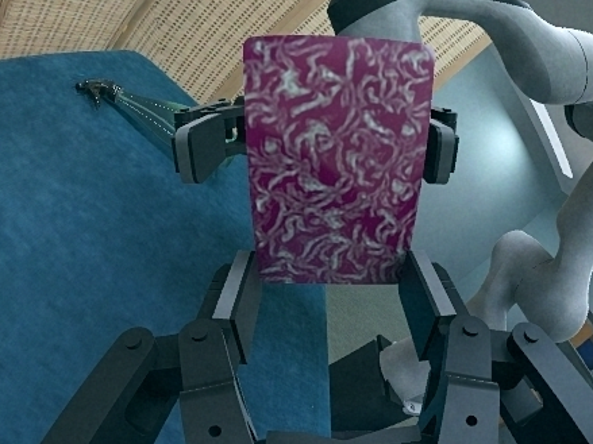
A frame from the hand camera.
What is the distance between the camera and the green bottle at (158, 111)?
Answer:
around 18 inches
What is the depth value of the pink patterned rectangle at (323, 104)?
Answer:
around 3 inches
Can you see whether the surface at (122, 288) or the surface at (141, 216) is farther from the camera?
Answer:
the surface at (141, 216)
